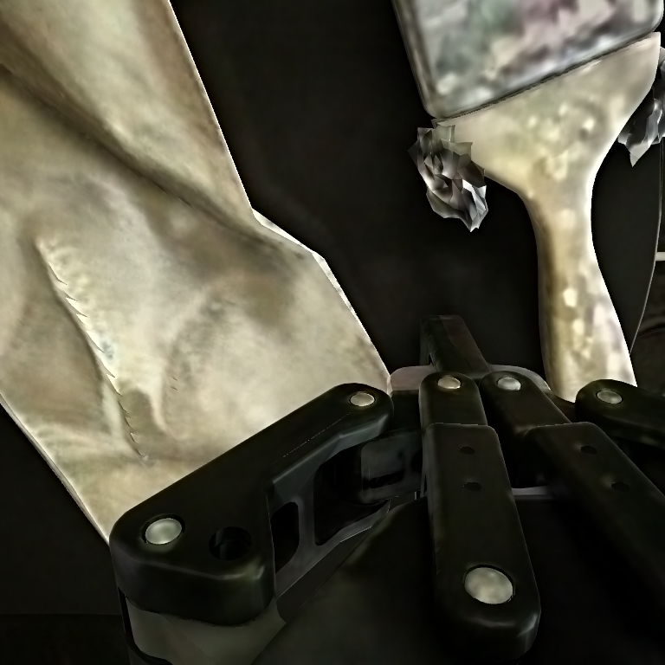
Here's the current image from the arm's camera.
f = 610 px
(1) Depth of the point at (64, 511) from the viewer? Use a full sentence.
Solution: The distance from the camera to the point at (64, 511) is 20.1 cm.
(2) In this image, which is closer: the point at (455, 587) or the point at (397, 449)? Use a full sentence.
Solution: Of the point at (455, 587) and the point at (397, 449), the shallower in depth is the point at (455, 587).
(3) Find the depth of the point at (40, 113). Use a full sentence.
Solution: Looking through the camera, the point at (40, 113) is about 14.6 cm away.
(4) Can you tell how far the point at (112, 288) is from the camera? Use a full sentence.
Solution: The range from the camera to the point at (112, 288) is 16.0 cm.
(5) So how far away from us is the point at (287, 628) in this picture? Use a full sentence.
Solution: The point at (287, 628) appears at a camera distance of 7.4 cm.
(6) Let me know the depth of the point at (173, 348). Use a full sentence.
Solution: The estimated depth of the point at (173, 348) from the camera is 16.6 cm.
